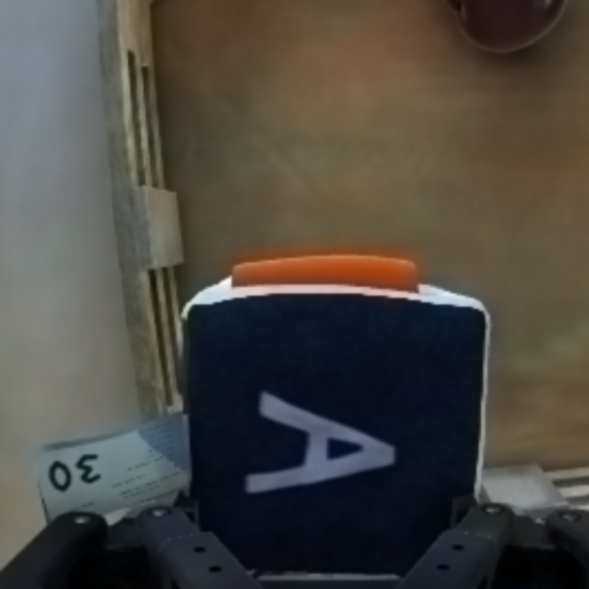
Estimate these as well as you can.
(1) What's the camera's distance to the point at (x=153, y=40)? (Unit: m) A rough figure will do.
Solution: 0.28
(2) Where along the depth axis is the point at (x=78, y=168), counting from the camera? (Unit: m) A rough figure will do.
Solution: 0.29
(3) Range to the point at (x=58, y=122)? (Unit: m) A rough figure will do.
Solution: 0.29
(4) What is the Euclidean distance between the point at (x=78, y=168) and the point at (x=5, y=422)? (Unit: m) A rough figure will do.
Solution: 0.13
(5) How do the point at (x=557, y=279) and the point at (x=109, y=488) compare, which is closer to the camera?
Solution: point at (x=109, y=488)
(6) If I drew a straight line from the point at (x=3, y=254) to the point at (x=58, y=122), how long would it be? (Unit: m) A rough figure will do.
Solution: 0.07
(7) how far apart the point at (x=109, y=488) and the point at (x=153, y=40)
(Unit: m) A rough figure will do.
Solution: 0.21
